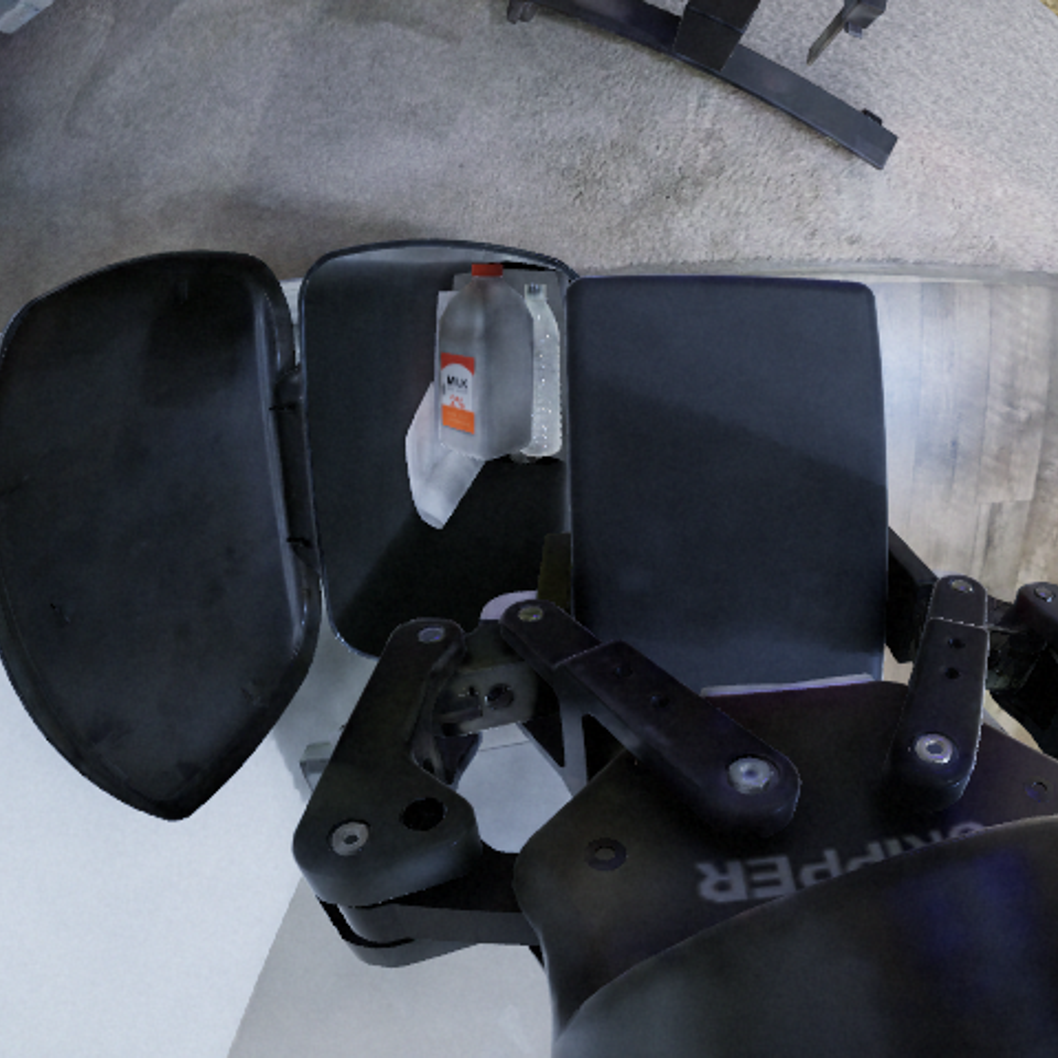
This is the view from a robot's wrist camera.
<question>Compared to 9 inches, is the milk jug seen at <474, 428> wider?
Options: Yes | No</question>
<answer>No</answer>
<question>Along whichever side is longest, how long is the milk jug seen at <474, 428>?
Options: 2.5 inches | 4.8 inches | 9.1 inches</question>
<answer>9.1 inches</answer>
